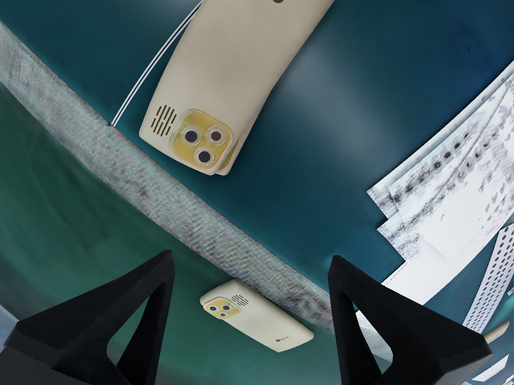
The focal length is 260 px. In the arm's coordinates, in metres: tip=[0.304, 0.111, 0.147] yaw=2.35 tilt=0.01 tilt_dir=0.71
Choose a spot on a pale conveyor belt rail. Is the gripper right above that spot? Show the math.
Pale conveyor belt rail: pixel (250, 261)
Spot straight below the gripper: (254, 189)
Error right in the image ≈ -0.001 m
Error up in the image ≈ -0.066 m
Image right, in the arm's axes = (cos(yaw), sin(yaw)) = (cos(2.35), sin(2.35)) = (-0.703, 0.711)
Image up, in the arm's axes = (-sin(yaw), cos(yaw)) = (-0.711, -0.703)
Move = error right × image right + error up × image up = -0.001 × (-0.703, 0.711) + (-0.066) × (-0.711, -0.703) = (0.048, 0.046) m
Goal = tip + move = (0.304, 0.111) + (0.048, 0.046) = (0.352, 0.157) m
Distance to move = √(0.048² + 0.046²) = 0.066 m
Lined up (within 0.02 m)? 0.066 ≥ 0.02, so no
